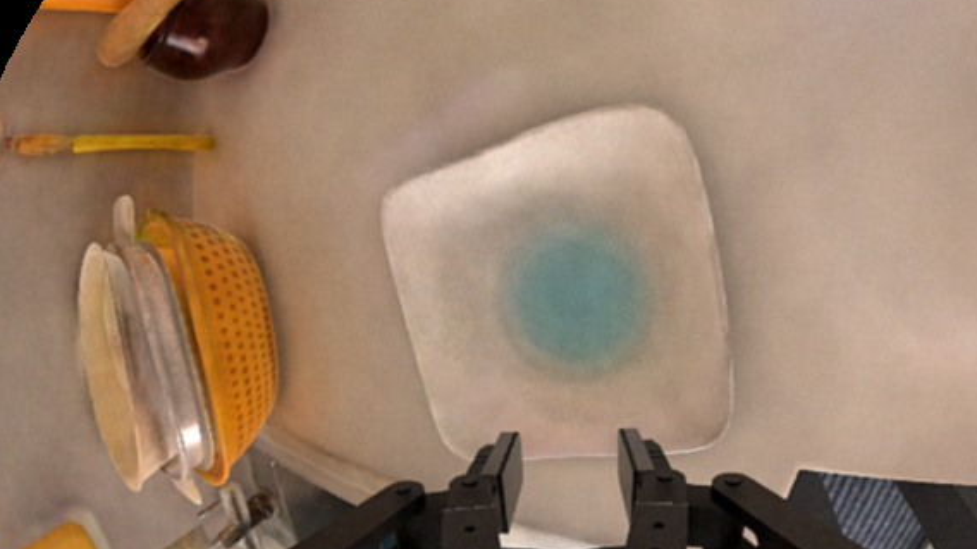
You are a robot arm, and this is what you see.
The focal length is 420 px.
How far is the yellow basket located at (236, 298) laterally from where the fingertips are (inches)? left: 9.6 inches
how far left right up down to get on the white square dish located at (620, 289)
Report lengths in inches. right: 1.0 inches / up: 2.3 inches
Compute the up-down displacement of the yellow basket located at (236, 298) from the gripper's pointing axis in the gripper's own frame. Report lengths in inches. up: 2.2 inches
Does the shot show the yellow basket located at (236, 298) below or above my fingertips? above
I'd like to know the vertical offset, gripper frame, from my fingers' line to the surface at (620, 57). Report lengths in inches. up: 7.1 inches
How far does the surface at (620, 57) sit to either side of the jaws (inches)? right: 1.0 inches
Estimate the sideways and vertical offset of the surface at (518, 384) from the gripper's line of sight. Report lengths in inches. left: 1.2 inches / up: 0.2 inches
